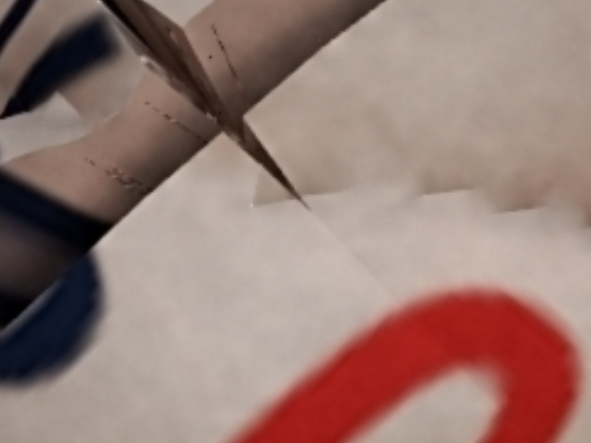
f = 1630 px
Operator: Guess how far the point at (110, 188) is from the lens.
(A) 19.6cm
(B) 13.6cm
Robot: B
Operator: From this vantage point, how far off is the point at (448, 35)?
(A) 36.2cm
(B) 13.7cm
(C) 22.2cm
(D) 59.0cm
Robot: B
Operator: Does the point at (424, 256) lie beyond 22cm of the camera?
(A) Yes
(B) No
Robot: B
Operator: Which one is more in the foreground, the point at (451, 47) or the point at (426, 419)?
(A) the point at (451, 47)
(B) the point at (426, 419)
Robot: B
